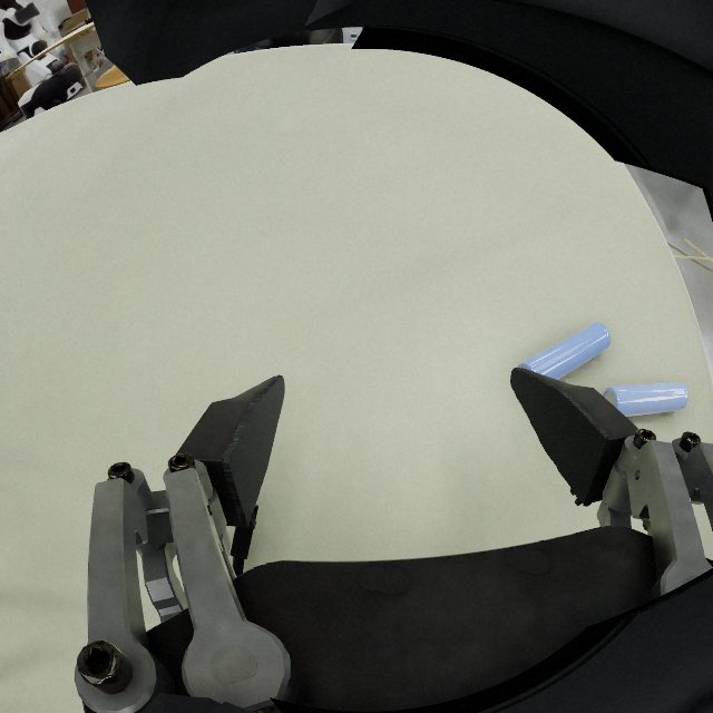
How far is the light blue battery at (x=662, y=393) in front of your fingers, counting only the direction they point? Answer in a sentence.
Along the tool axis, the light blue battery at (x=662, y=393) sits beyond the tool tip by 2.1 cm.
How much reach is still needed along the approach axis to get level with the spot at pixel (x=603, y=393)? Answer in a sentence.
Ignoring sideways offset, the spot at pixel (x=603, y=393) is ahead of the fingertips along the gripper's axis by 3.6 cm.
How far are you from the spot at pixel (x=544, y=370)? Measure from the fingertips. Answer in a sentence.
The Euclidean distance from the gripper fingertips to the spot at pixel (x=544, y=370) is 9.0 cm.
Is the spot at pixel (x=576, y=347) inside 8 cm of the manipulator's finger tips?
no
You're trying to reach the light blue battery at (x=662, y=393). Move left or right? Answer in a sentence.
To reach the light blue battery at (x=662, y=393), the hand has to go right.
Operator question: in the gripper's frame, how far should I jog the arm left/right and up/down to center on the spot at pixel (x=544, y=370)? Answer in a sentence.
The in-plane displacement from the gripper axis to the spot at pixel (x=544, y=370) amounts to 8.2 cm to the right and 1.5 cm down.
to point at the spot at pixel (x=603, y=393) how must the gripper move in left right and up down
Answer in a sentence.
The end effector points straight at the spot at pixel (x=603, y=393) after shifting 12.7 cm to the right and 3.0 cm down.
